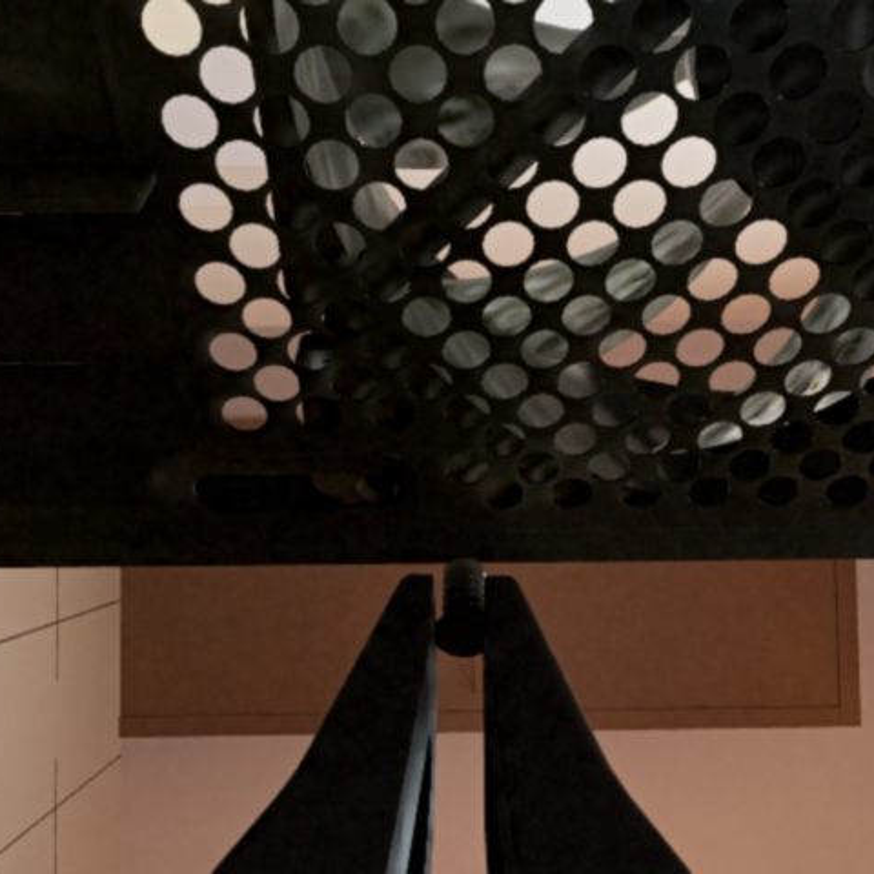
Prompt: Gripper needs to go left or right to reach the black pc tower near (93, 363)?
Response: left

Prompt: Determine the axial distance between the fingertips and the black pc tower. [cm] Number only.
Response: 1.4

